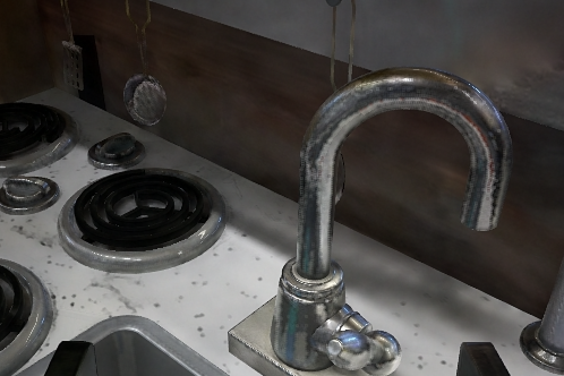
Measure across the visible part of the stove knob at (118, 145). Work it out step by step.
Physical span: about 3.9 cm
Endpoints: (96, 153), (135, 140)
Span in the image = sqrt((135 - 96)^2 + (153 - 140)^2) = 41 px
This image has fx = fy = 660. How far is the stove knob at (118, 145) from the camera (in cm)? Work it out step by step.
Distance = focal length * physical span / span in the image = 660 * 3.9 / 41 = 62.8 cm
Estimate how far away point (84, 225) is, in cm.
50.0
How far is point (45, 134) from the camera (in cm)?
61.8
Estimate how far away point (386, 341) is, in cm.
35.4
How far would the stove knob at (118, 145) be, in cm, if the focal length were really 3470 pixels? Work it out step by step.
Distance = focal length * physical span / span in the image = 3470 * 3.9 / 41 = 330.1 cm
